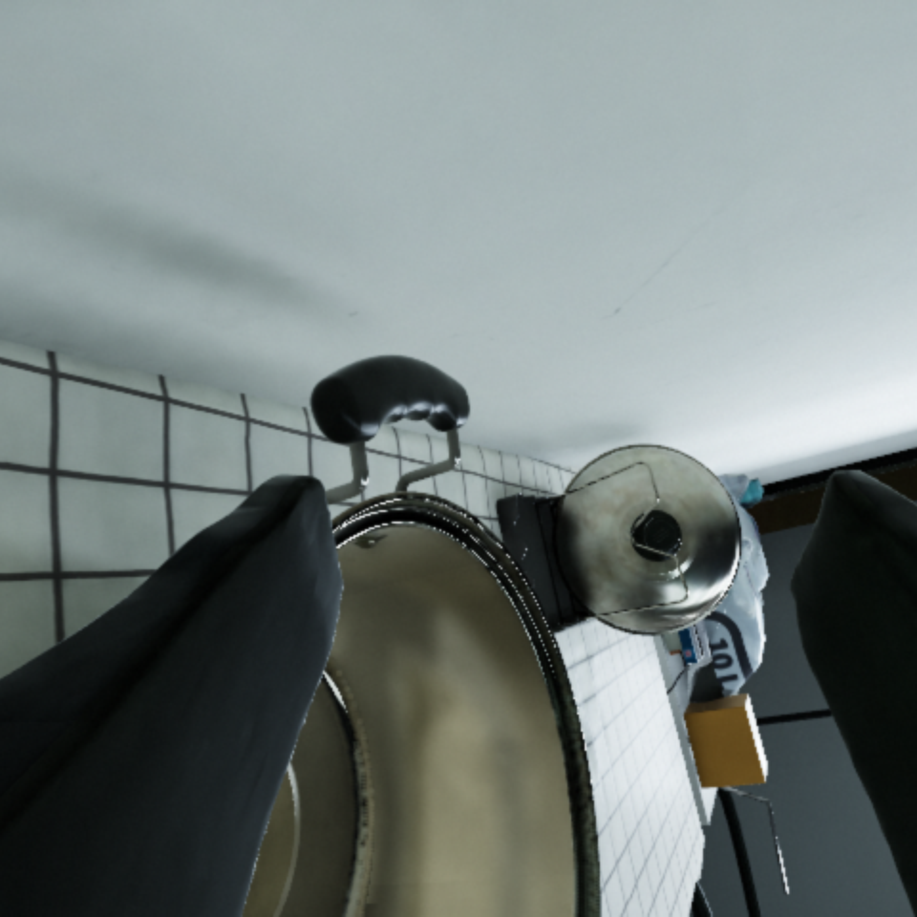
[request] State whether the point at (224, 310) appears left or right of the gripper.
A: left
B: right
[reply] A
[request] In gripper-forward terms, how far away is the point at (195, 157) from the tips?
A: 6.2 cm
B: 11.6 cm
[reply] B
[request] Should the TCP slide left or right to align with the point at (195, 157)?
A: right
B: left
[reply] B
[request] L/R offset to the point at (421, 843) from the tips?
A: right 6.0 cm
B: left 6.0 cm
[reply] B
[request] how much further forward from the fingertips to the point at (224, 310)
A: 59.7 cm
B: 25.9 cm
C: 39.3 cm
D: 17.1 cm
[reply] D
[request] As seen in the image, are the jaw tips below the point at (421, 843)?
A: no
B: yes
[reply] A
